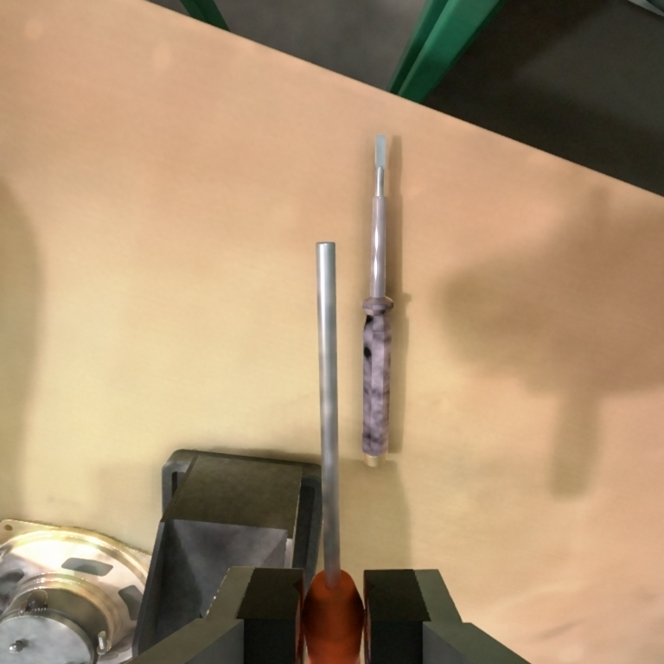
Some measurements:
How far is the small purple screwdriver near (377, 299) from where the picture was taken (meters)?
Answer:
0.15 m
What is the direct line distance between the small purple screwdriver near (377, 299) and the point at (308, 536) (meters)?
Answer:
0.12 m
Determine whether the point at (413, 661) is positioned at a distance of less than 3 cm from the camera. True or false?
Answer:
false
